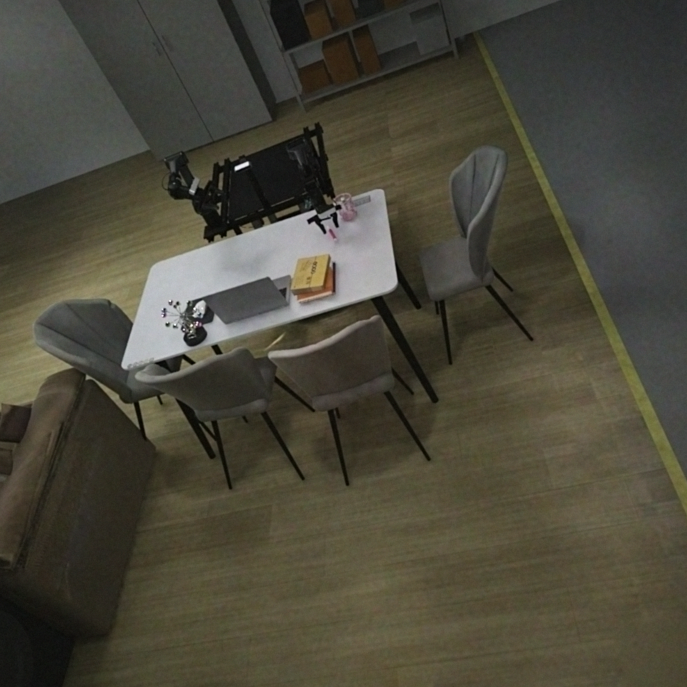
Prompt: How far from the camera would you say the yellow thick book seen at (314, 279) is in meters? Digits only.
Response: 2.66

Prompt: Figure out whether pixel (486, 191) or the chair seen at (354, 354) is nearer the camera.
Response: chair seen at (354, 354)

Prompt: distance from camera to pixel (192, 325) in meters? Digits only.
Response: 2.73

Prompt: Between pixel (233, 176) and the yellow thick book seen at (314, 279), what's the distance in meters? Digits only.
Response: 1.46

